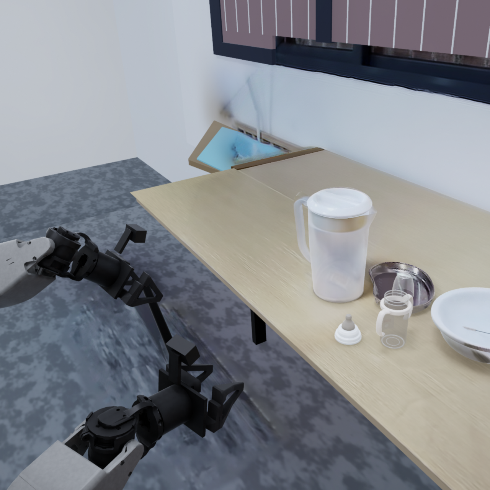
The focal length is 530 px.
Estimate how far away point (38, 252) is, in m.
0.88
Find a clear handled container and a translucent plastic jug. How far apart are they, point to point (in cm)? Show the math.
Clear handled container: pixel (391, 326), depth: about 96.3 cm
Translucent plastic jug: pixel (337, 251), depth: about 107.2 cm
Offset across the image: about 15.7 cm
Depth offset = 107.2 - 96.3 = 10.9 cm
Distance = sqrt(offset across the image^2 + depth offset^2) = sqrt(15.7^2 + 10.9^2) = 19.1 cm
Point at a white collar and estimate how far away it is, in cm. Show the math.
Pixel: (344, 335)
Edges: (334, 333), (361, 335)
Apparent size = sqrt((361 - 334)^2 + (335 - 333)^2) = 27 px
Real size: about 5.0 cm
Distance from the camera = focal length * real size / apparent size = 530 * 5.0 / 27 = 98.1 cm
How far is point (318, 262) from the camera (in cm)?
111.0
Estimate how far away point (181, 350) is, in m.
0.74
